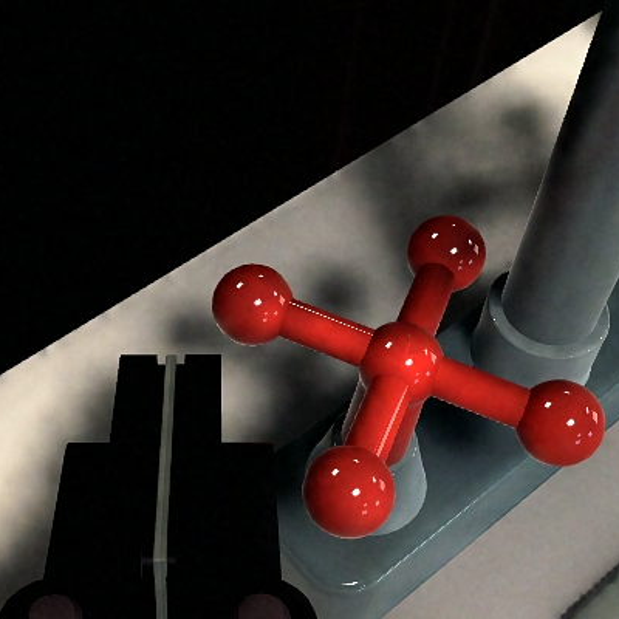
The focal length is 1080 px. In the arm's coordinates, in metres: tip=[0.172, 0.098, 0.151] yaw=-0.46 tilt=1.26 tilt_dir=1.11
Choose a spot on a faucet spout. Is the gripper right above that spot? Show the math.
Faucet spout: at (585, 183)
Where the gripper would land: (182, 576)
Gap right in the picture ≈ 0.062 m
Gap up in the picture ≈ 0.031 m
Picture right, in the arm's axes = (cos(yaw), sin(yaw)) = (cos(-0.46), sin(-0.46)) = (0.896, -0.444)
Picture up, in the arm's axes = (-sin(yaw), cos(yaw)) = (0.444, 0.896)
Move = gap right * picture right + gap up * picture up = 0.062 * (0.896, -0.444) + 0.031 * (0.444, 0.896) = (0.069, 0.000) m
Goal = tip + move = (0.172, 0.098) + (0.069, 0.000) = (0.241, 0.098) m
Distance to move = sqrt(0.069^2 + 0.000^2) = 0.069 m
Lined up (within 0.02 m)? 0.069 >= 0.02, so no
